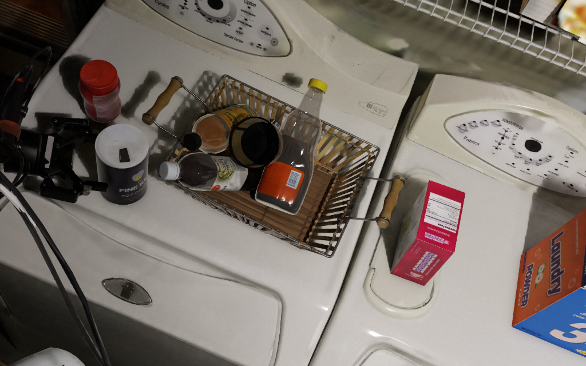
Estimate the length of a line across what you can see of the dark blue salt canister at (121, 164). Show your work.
Physical size ≈ 8.2 cm
Edge pixels: (96, 164), (148, 164)
Size in the image = 148 - 96 = 52 px
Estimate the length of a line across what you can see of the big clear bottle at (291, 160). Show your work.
Physical size ≈ 23.3 cm
Edge pixels: (274, 208), (319, 88)
Size in the image = √((319 - 274)² + (208 - 88)²) = 128 px
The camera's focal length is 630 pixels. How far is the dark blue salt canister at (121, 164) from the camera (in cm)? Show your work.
Distance = focal length × physical size / size in the image = 630 × 8.2 / 52 = 99.3 cm
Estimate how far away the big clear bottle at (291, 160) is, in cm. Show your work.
Distance = focal length × physical size / size in the image = 630 × 23.3 / 128 = 114.7 cm
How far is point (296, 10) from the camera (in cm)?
128.4
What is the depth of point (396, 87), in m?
1.292
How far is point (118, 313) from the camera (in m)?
1.111
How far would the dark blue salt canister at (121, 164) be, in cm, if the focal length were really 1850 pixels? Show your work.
Distance = focal length × physical size / size in the image = 1850 × 8.2 / 52 = 291.7 cm
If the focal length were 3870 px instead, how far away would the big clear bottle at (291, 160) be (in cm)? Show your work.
Distance = focal length × physical size / size in the image = 3870 × 23.3 / 128 = 704.5 cm
